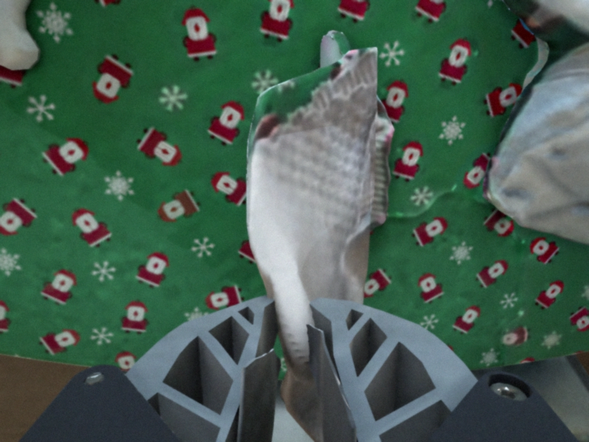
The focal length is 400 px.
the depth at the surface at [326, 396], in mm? 75 mm
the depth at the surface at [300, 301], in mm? 106 mm
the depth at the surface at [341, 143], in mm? 161 mm
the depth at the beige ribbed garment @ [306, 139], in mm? 146 mm
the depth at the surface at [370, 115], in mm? 169 mm
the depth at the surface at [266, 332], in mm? 108 mm
